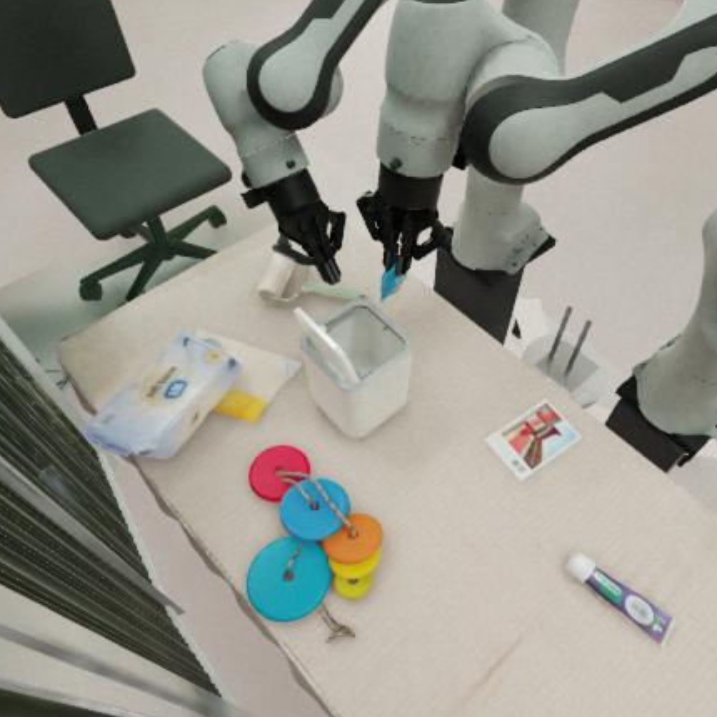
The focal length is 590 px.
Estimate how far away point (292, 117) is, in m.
0.711
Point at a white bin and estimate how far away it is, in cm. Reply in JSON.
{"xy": [357, 392], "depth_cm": 86.0}
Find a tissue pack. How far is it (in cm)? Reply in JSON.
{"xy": [165, 414], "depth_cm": 90.6}
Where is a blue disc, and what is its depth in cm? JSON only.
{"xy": [295, 512], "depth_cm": 87.2}
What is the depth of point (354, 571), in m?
0.827
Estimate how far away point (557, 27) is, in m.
0.865
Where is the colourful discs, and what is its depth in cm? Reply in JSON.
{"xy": [267, 581], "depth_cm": 83.2}
